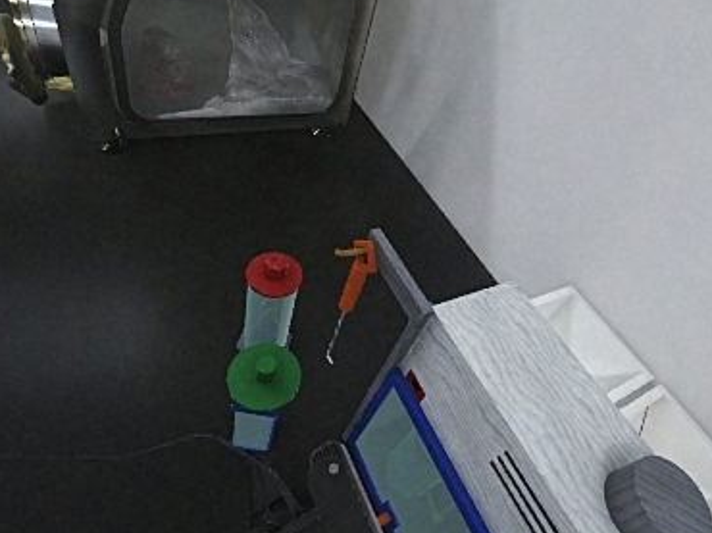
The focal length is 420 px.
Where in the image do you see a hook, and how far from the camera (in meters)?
[351, 299], 0.378 meters

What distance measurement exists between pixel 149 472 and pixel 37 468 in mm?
97

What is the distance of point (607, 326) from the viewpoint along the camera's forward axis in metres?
0.552

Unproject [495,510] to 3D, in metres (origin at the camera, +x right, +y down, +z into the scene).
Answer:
(0.096, 0.163, 0.283)

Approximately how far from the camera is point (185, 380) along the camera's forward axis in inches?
19.76

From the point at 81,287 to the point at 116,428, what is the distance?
19.3 centimetres

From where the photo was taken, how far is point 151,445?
453mm

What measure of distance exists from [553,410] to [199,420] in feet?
1.223

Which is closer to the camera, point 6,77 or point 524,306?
point 524,306

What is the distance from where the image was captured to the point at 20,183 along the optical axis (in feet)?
2.066

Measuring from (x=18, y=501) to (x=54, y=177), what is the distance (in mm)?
450

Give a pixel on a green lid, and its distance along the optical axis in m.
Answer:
[274,376], 0.399 m

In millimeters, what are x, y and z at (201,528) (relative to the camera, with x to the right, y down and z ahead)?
(-143, 247, 418)

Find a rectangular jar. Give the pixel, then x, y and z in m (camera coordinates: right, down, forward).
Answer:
(251, 426), at (-0.098, 0.153, 0.417)

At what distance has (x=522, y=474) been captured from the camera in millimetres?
251

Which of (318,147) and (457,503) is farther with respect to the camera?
(318,147)

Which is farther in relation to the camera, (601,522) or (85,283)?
(85,283)

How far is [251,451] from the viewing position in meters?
0.465

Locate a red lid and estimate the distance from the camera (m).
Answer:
(278, 281), 0.438 m

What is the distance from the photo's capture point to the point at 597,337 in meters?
0.560

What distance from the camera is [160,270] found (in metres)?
0.588
